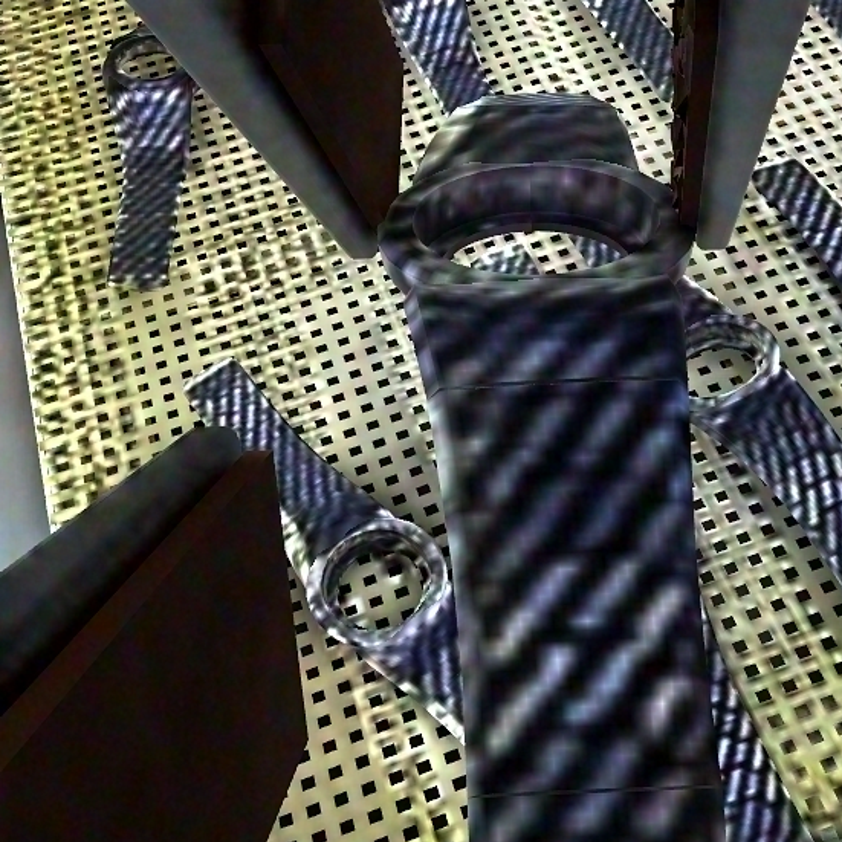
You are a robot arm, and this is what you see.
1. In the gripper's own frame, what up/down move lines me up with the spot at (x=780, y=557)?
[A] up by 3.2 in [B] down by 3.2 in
[B]
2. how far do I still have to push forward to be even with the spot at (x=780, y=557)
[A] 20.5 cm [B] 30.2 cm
[A]
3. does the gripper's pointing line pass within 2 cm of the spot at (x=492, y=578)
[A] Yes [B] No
[A]
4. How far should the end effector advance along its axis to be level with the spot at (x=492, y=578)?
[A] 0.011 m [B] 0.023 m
[A]
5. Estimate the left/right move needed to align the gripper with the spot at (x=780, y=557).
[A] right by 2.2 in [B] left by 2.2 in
[A]
